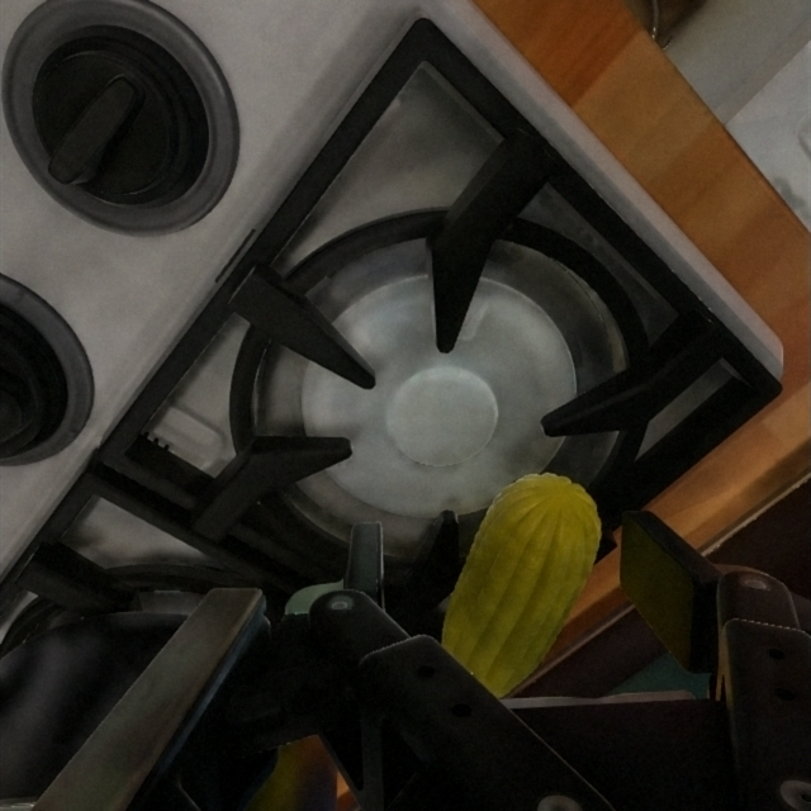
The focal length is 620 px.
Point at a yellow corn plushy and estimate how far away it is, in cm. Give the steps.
Position in the image: (493, 621)
Opposite edges: (467, 555), (573, 608)
Size in pixels = √((573 − 467)² + (608 − 555)²) = 119 px
Physical size ≈ 3.0 cm
Depth = focal length × physical size / size in pixels = 620 × 3.0 / 119 = 15.6 cm
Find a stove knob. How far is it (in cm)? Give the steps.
Position in the image: (105, 83)
Opposite edges: (87, 193), (154, 41)
Size in pixels = √((154 − 87)² + (193 − 41)²) = 166 px
Physical size ≈ 3.5 cm
Depth = focal length × physical size / size in pixels = 620 × 3.5 / 166 = 13.1 cm
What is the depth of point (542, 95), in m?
0.148
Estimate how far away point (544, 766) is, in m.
0.069
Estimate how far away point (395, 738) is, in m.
0.089
